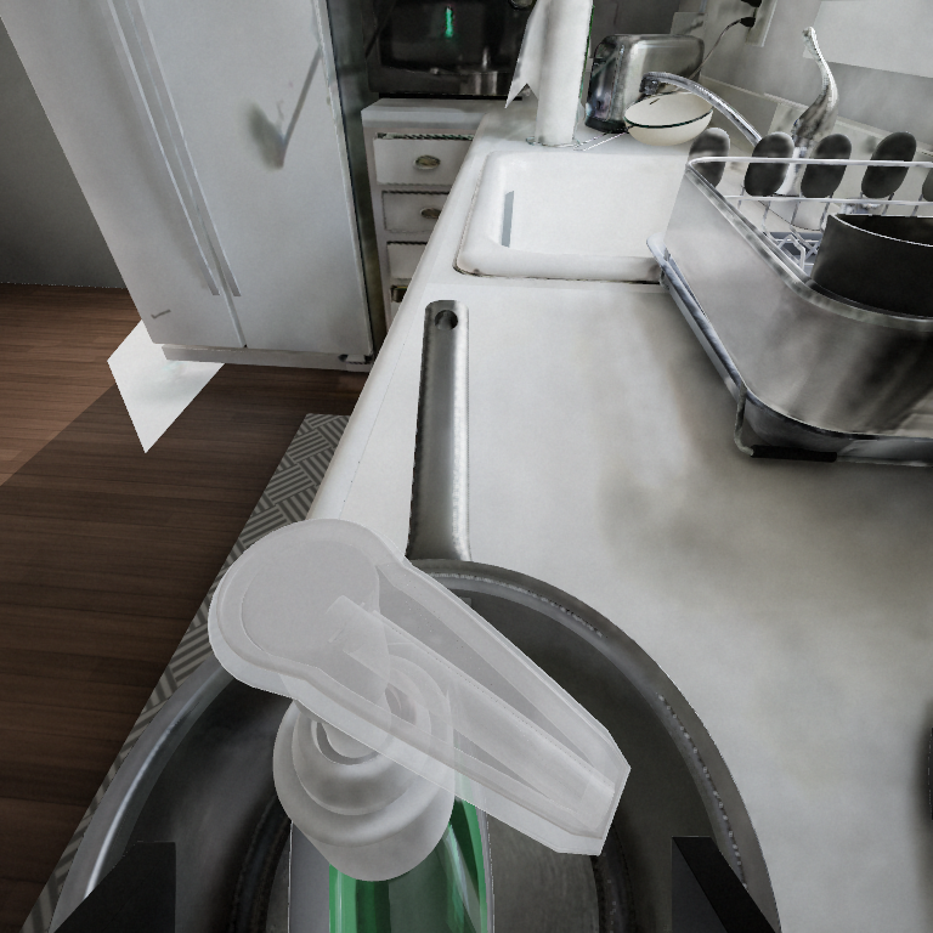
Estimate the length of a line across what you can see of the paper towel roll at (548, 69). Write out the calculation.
Actual span: about 14.5 cm
Opposite edges: (516, 64), (581, 74)
Span in pixels = sqrt((581 - 516)^2 + (74 - 64)^2) = 66 px
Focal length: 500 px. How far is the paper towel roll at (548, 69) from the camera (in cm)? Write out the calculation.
Distance from the camera = focal length * actual span / span in pixels = 500 * 14.5 / 66 = 109.8 cm
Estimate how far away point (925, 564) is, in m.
0.274
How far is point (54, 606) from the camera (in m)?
1.273
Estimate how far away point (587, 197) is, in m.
1.007
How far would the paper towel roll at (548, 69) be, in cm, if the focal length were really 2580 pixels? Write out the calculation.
Distance from the camera = focal length * actual span / span in pixels = 2580 * 14.5 / 66 = 566.8 cm
